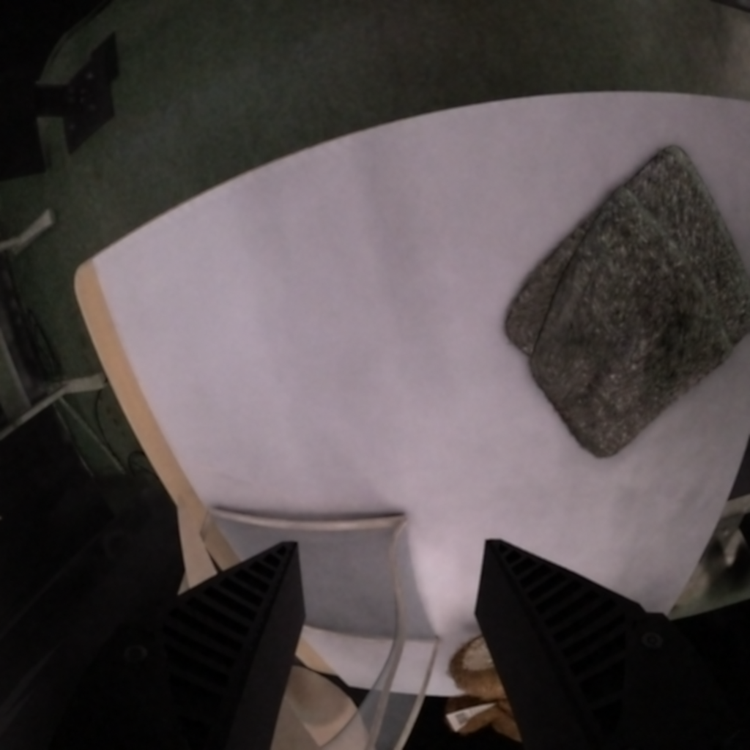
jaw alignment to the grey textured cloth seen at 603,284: right 12 cm / up 10 cm
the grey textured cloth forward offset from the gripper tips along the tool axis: 9 cm
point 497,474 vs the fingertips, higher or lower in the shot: higher
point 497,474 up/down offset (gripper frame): down 3 cm
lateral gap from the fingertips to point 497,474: right 8 cm
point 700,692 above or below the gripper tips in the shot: below
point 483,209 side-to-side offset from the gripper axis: right 5 cm
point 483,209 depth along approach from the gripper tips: 10 cm
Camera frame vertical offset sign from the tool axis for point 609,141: up
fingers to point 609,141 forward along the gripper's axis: 6 cm
